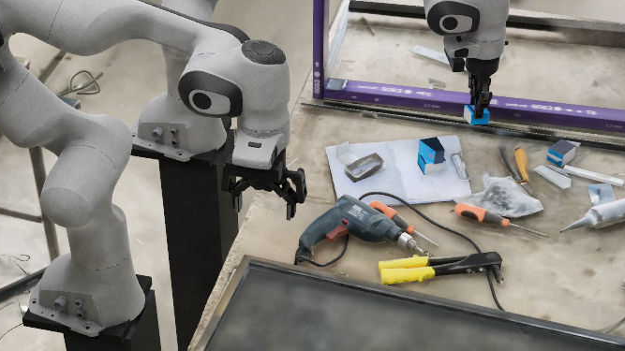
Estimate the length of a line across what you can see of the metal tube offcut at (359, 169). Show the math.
Real span: about 9.2 cm
Endpoints: (346, 175), (383, 160)
Span in the image = sqrt((383 - 346)^2 + (175 - 160)^2) = 40 px
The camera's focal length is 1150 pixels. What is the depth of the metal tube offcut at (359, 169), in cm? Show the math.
Depth = focal length * real span / span in the image = 1150 * 9.2 / 40 = 264.5 cm
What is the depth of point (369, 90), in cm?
280.5
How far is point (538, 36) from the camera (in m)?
3.042
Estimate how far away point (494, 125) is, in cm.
274.1
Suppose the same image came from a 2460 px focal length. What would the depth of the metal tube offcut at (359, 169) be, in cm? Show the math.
Depth = focal length * real span / span in the image = 2460 * 9.2 / 40 = 565.8 cm
